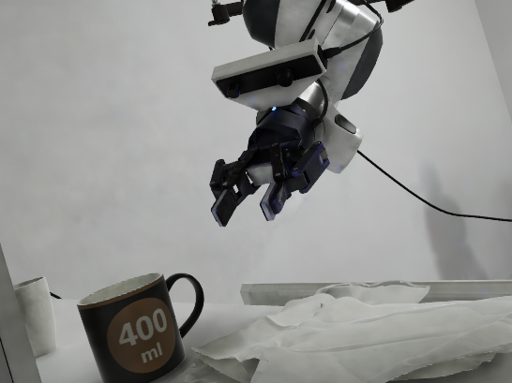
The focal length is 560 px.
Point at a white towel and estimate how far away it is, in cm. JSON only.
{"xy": [343, 311], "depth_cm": 53.1}
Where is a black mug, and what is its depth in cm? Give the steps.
Location: (130, 359)
Endpoints: (90, 347), (202, 310)
Span in the image = √((202 − 90)² + (347 − 310)²) = 118 px
Physical span ≈ 12.3 cm
Distance = focal length × physical span ÷ span in the image = 560 × 12.3 ÷ 118 = 58.4 cm
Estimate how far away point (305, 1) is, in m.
0.668
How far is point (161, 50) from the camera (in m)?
1.835
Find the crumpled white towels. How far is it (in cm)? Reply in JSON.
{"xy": [417, 343], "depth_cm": 40.5}
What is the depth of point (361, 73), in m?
0.692
